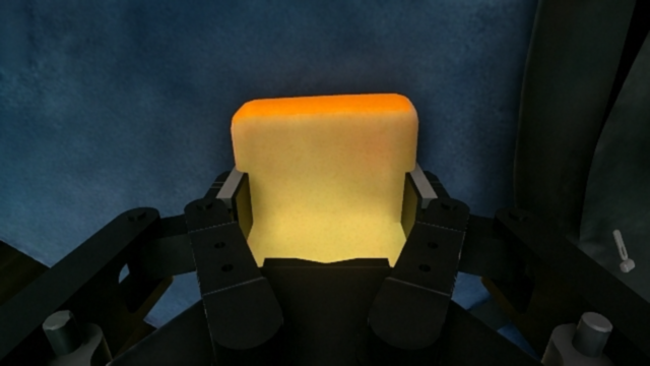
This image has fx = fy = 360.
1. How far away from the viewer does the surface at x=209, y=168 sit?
The distance from the camera to the surface at x=209, y=168 is 6.4 inches.
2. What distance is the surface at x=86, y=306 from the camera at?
The surface at x=86, y=306 sits 3.2 inches from the camera.
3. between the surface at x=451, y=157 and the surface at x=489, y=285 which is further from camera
Of the surface at x=451, y=157 and the surface at x=489, y=285, the one with the larger depth is the surface at x=451, y=157.
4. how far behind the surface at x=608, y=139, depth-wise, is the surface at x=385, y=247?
Subtracting the depth of the surface at x=608, y=139 from that of the surface at x=385, y=247 gives 2.3 inches.
